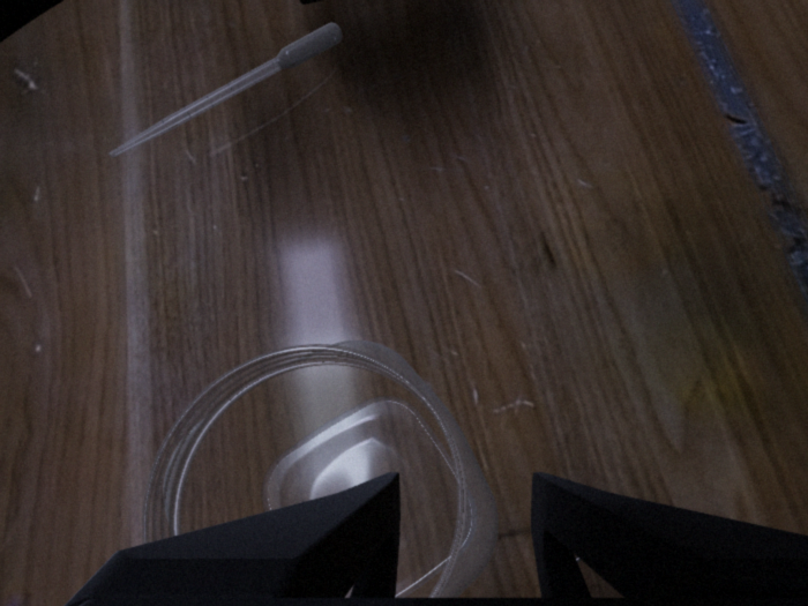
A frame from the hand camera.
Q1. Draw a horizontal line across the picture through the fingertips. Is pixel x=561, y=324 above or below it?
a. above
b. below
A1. a

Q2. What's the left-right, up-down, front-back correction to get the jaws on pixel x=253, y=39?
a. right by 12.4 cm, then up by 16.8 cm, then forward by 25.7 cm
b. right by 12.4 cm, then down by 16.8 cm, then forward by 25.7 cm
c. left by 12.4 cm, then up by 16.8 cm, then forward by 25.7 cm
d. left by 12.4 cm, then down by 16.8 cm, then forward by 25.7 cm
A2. c

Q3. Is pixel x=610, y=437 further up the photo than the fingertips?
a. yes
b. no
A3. a

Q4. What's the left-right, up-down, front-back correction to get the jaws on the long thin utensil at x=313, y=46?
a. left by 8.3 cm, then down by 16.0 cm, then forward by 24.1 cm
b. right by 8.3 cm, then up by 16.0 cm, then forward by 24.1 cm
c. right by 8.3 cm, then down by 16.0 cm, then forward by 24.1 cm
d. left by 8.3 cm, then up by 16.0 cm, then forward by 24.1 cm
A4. d

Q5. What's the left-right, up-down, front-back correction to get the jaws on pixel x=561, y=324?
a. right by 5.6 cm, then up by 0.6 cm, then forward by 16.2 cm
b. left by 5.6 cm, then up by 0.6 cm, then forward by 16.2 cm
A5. a

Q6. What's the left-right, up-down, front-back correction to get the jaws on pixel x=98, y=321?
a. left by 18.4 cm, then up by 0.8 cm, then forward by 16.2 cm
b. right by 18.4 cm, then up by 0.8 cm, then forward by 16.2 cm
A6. a

